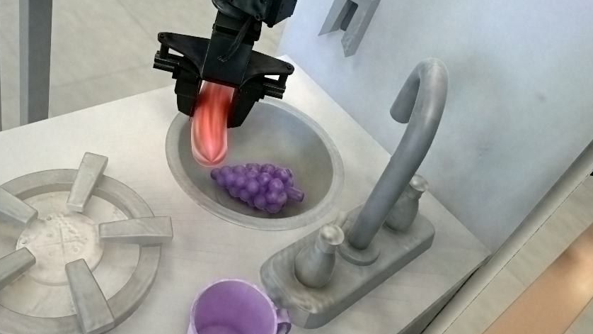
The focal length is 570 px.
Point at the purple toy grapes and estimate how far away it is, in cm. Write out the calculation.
Location: (247, 184)
Opposite edges: (211, 170), (304, 197)
Size in the image = √((304 − 211)² + (197 − 170)²) = 97 px
Actual size ≈ 9.0 cm
Distance from the camera = focal length × actual size ÷ size in the image = 570 × 9.0 ÷ 97 = 52.9 cm
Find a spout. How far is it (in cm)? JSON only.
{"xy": [428, 74], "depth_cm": 38.2}
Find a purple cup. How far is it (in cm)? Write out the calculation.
Location: (220, 325)
Opposite edges: (190, 319), (290, 319)
Size in the image = 290 − 190 = 100 px
Actual size ≈ 6.0 cm
Distance from the camera = focal length × actual size ÷ size in the image = 570 × 6.0 ÷ 100 = 34.2 cm
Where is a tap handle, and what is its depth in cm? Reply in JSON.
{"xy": [315, 257], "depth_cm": 38.6}
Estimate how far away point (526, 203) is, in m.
0.462
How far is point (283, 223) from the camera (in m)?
0.453
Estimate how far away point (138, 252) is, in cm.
39.7
